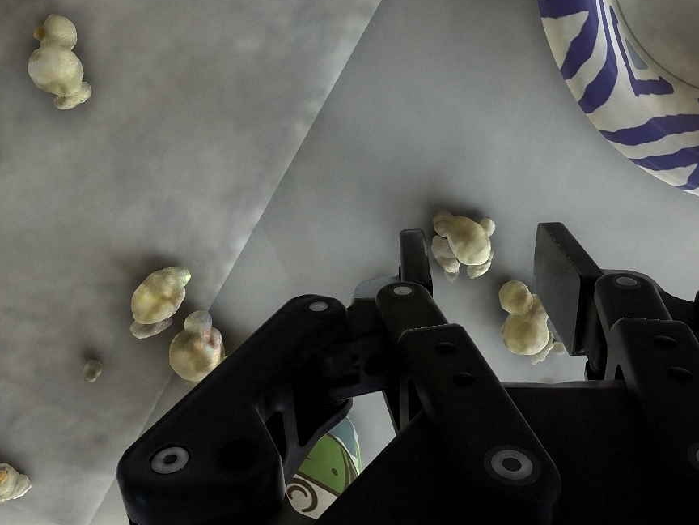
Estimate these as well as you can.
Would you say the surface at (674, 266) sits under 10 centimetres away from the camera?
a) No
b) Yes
a
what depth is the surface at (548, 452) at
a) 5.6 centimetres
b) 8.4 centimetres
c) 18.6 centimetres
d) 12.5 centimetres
b
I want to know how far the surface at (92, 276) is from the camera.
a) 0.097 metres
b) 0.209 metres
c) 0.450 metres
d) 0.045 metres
b
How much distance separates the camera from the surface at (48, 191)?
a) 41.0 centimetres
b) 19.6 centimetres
b
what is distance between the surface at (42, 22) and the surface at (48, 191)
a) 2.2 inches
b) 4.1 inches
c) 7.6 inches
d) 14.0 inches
a
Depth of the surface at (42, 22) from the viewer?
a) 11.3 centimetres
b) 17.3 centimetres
b
